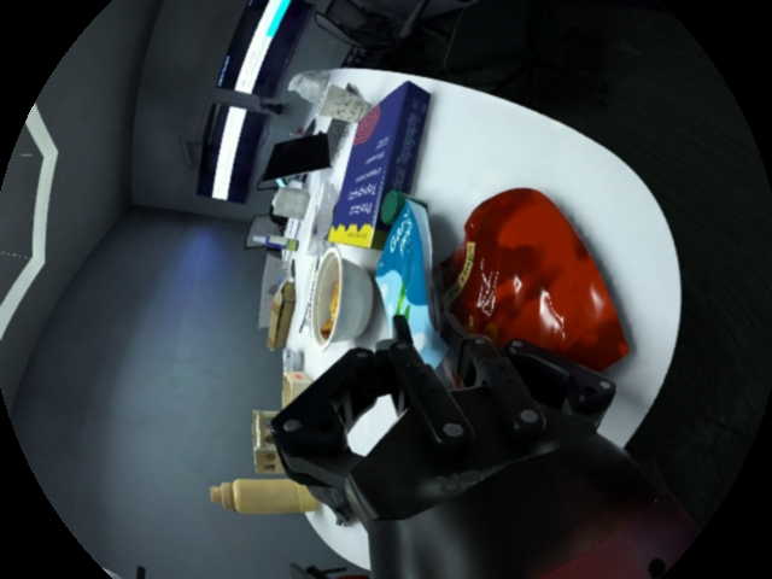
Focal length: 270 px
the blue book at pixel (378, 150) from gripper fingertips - 27.8 centimetres.
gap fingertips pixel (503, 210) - 9.8 centimetres.
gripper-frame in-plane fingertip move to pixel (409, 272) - Right 0.3 centimetres / up 1.8 centimetres.
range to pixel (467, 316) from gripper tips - 3.7 centimetres.
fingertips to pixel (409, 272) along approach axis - 7.0 centimetres.
